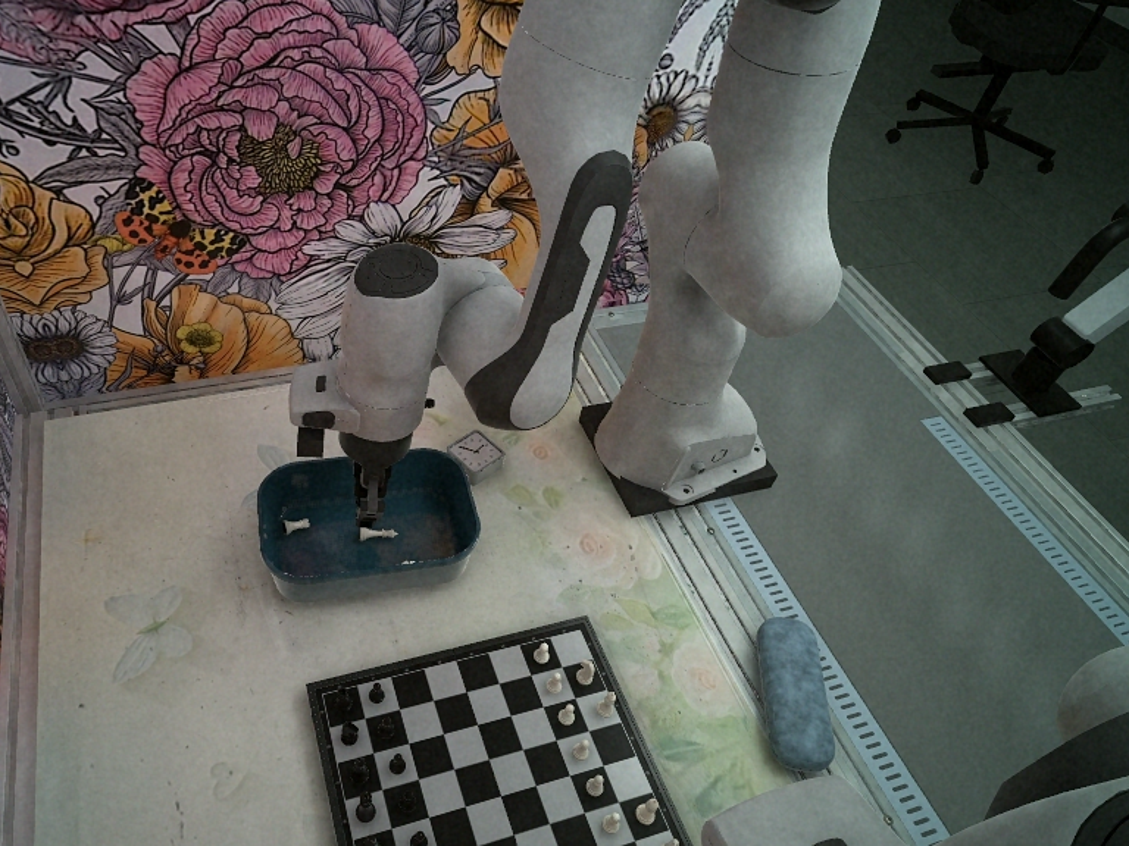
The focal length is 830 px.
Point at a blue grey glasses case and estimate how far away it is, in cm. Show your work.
Pixel: (787, 648)
Endpoints: (780, 616), (806, 772)
Size in pixels = sqrt((806 - 780)**2 + (772 - 616)**2) = 158 px
Actual size ~ 16.1 cm
Distance = focal length * actual size / size in pixels = 830 * 16.1 / 158 = 84.6 cm
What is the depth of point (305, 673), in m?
0.866
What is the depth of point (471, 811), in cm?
76.9
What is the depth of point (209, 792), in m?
0.780
